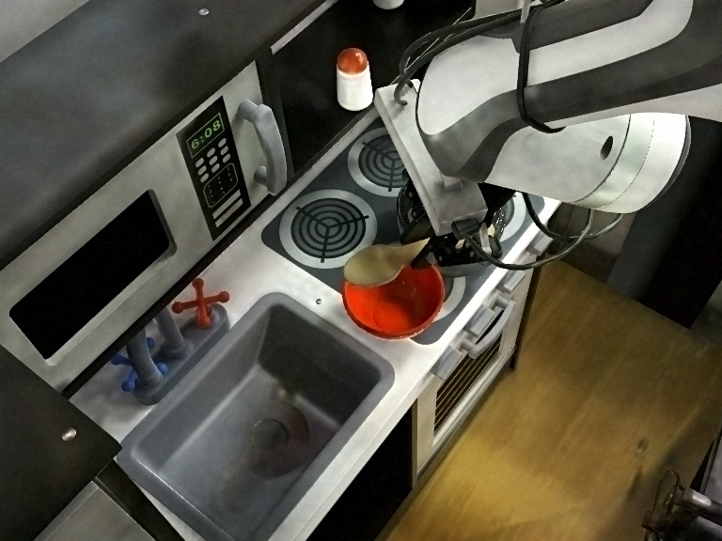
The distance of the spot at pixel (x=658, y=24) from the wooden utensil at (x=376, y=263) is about 46 centimetres.
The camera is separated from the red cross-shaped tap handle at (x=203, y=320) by 82 centimetres.
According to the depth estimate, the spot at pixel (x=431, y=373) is 91 centimetres from the camera.
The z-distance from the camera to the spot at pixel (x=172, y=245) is 65 centimetres.
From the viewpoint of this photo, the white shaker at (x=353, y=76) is 73 centimetres away.
